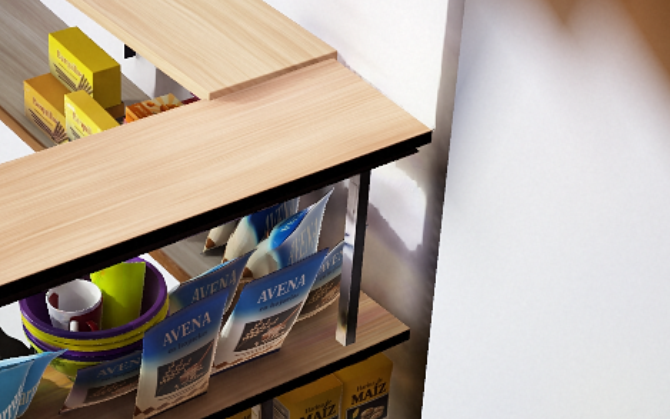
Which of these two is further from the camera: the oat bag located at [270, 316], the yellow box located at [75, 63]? The yellow box
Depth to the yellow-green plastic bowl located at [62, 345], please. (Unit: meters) 3.06 m
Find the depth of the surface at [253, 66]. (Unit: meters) 3.20 m
